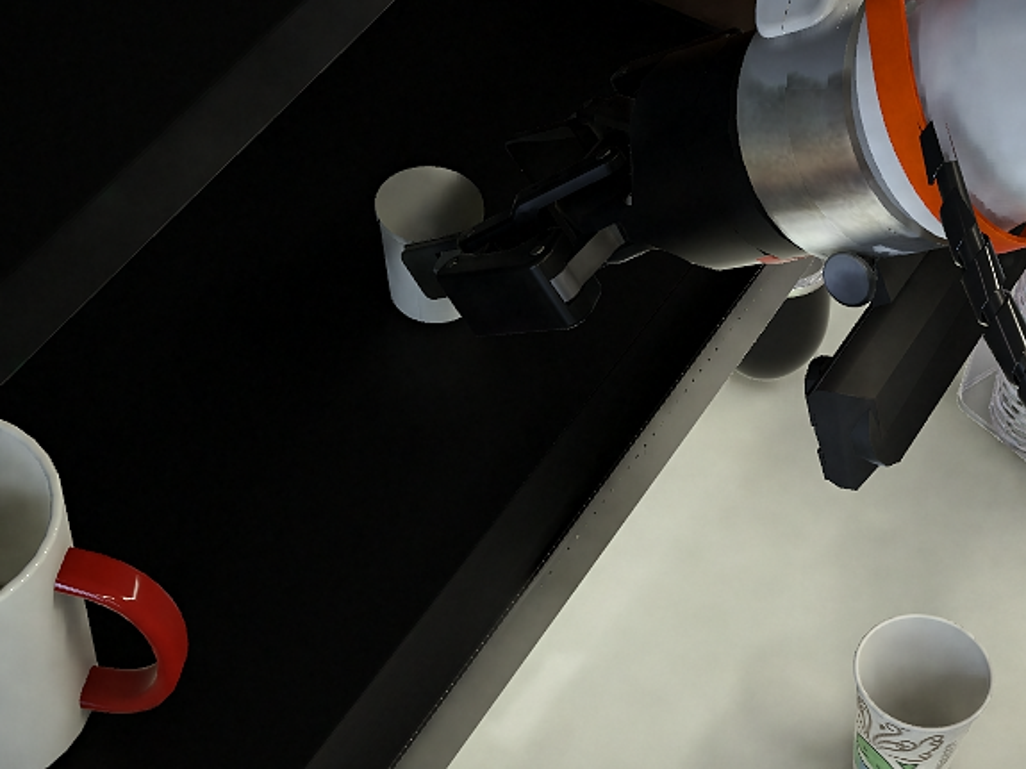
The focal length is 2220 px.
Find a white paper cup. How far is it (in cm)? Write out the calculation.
Position in the image: (946, 684)
Endpoints: (856, 691), (993, 691)
Span in the image = 993 - 856 = 137 px
True span ≈ 8.6 cm
Depth = focal length · true span / span in the image = 2220 · 8.6 / 137 = 139.4 cm
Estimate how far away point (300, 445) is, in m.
0.80
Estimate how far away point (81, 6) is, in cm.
49.5
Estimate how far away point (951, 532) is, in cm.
160.8
